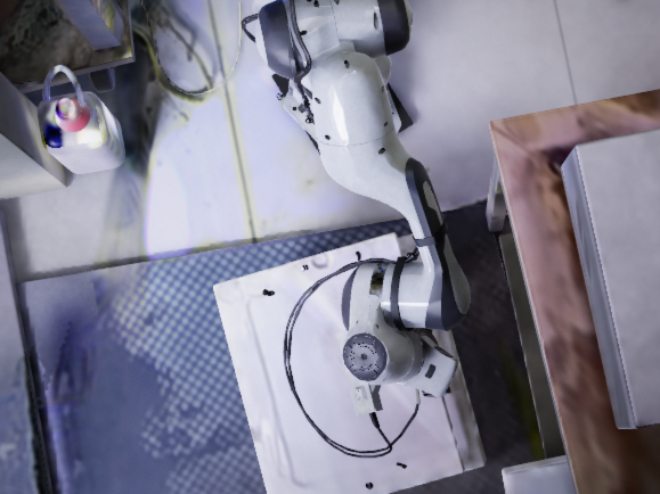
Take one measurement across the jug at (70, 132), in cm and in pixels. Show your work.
Actual size ≈ 11.8 cm
Endpoints: (50, 153), (101, 101)
Size in the image = sqrt((101 - 50)^2 + (153 - 101)^2) = 73 px
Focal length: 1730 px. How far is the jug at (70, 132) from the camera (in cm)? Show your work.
Distance from the camera = focal length * actual size / size in the image = 1730 * 11.8 / 73 = 279.6 cm
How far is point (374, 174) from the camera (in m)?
2.377
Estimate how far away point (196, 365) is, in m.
3.025
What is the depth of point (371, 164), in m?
2.370
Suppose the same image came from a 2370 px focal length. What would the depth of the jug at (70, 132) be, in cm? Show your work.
Distance from the camera = focal length * actual size / size in the image = 2370 * 11.8 / 73 = 383.1 cm
